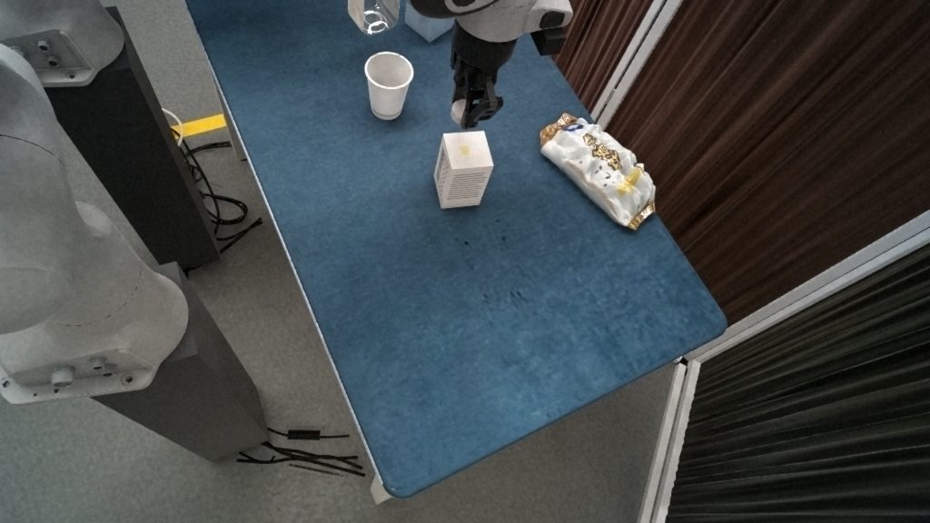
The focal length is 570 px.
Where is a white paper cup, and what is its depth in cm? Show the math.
Pixel: (383, 82)
Endpoints: (385, 51), (397, 117)
Apparent size = sqrt((397 - 385)^2 + (117 - 51)^2) = 67 px
True size ≈ 10.4 cm
Distance from the camera = focal length * true size / apparent size = 570 * 10.4 / 67 = 88.5 cm
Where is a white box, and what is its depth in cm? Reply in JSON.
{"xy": [468, 166], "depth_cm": 80.9}
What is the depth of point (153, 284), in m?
0.67
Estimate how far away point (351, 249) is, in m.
0.84
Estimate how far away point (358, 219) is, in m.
0.87
